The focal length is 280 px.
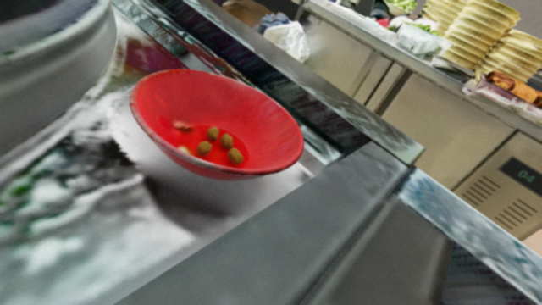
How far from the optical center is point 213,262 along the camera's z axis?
0.124m

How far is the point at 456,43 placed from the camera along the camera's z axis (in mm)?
1435

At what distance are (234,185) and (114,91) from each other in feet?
0.505

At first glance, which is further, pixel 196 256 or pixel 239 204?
pixel 239 204

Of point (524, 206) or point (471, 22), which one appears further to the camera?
point (471, 22)

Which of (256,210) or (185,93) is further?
(185,93)

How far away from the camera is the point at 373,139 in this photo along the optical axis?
30.0 centimetres

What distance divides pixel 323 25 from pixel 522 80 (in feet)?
3.319

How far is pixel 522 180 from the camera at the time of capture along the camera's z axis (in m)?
1.152

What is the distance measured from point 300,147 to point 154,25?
1.000ft

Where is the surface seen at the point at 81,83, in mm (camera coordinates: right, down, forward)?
(-158, -58, 231)

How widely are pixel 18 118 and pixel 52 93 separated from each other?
3.2 centimetres

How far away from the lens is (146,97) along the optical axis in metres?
0.225

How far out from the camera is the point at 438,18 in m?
1.613

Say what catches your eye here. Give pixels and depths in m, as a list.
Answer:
- red bowl (175, 94): 0.262 m

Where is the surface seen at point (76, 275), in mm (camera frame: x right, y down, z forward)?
(-98, 62, 139)

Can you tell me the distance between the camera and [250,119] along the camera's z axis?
0.959 feet

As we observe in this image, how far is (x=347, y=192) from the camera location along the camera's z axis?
8.09 inches
